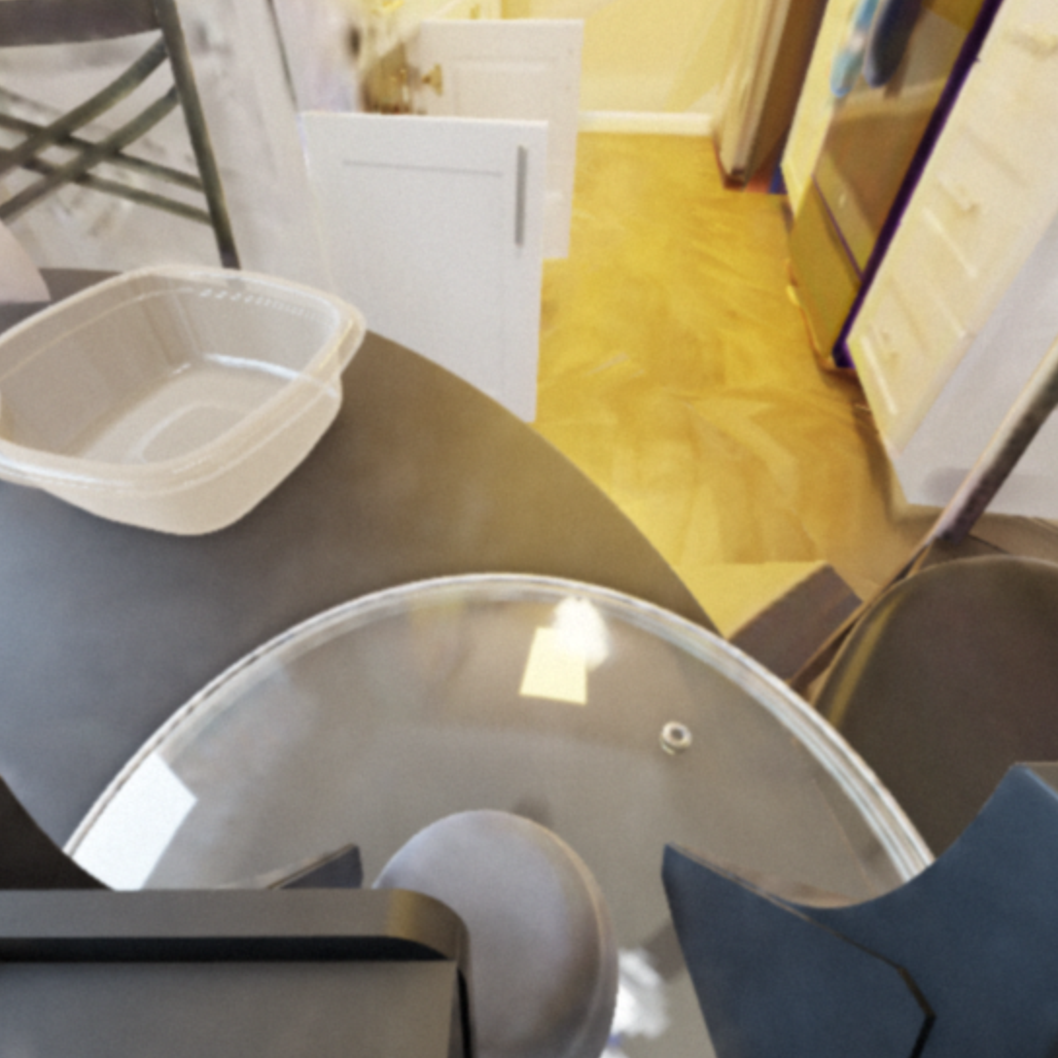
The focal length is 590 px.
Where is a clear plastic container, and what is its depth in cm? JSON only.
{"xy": [226, 376], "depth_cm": 37.0}
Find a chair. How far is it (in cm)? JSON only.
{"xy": [72, 8], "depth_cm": 76.0}
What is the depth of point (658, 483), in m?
1.363
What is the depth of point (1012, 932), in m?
0.049
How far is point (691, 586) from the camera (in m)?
1.171
